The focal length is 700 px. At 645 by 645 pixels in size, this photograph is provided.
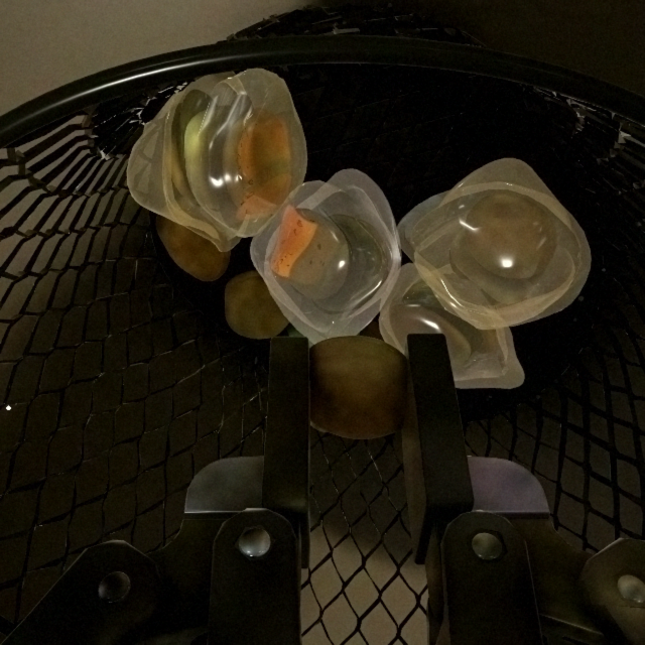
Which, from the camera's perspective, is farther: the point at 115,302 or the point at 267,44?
the point at 115,302

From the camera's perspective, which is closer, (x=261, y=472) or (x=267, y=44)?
(x=267, y=44)

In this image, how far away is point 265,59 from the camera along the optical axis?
74 millimetres

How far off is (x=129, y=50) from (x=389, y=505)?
0.646ft

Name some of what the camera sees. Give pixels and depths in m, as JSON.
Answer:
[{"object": "black wire basket", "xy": [128, 87], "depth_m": 0.076}]

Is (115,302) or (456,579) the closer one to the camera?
(456,579)

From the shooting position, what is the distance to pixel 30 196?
8.11 inches

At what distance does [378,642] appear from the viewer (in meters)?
0.354

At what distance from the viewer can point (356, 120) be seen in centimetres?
19.0

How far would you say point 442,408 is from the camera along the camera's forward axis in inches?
4.62

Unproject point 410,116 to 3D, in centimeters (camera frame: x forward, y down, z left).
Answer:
(18.9, -5.6, -2.4)

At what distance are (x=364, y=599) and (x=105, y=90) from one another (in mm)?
302

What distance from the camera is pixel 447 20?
17.4cm

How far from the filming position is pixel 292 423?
115 mm

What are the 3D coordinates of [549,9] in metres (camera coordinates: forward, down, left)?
(0.172, -0.077, -0.056)

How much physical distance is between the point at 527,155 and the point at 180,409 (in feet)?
0.490

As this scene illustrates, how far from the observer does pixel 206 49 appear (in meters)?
0.074
